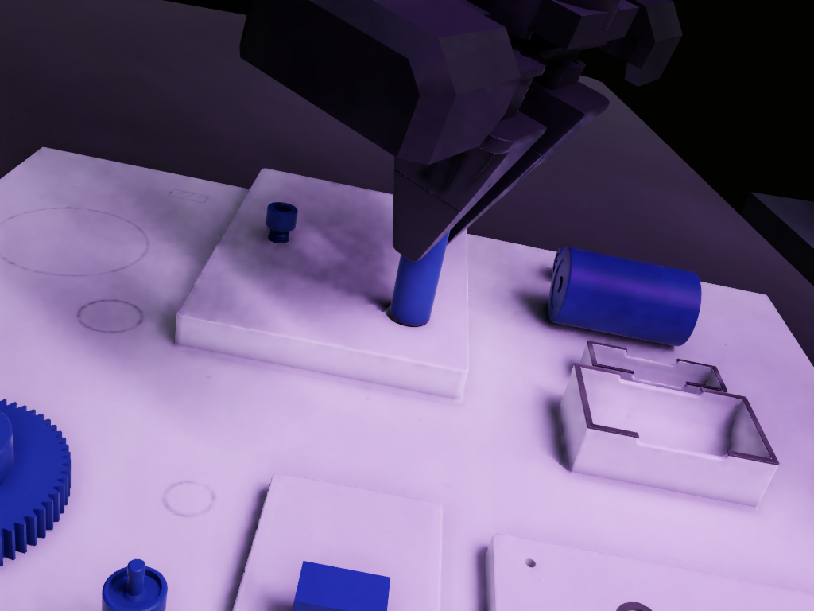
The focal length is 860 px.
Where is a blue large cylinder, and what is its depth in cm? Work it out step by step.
Pixel: (587, 275)
Edge pixels: (551, 282), (699, 312)
Size in pixels = sqrt((699 - 551)^2 + (312 - 282)^2) = 151 px
Actual size: about 6.4 cm
Distance from the camera = focal length * actual size / size in pixels = 860 * 6.4 / 151 = 36.5 cm
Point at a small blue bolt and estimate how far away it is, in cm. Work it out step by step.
Pixel: (280, 214)
Edge pixels: (277, 243), (283, 203)
Size in pixels = sqrt((283 - 277)^2 + (243 - 203)^2) = 40 px
Actual size: about 1.7 cm
Distance from the camera = focal length * actual size / size in pixels = 860 * 1.7 / 40 = 36.5 cm
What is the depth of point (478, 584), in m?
0.241
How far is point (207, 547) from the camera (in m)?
0.234
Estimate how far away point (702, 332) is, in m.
0.404
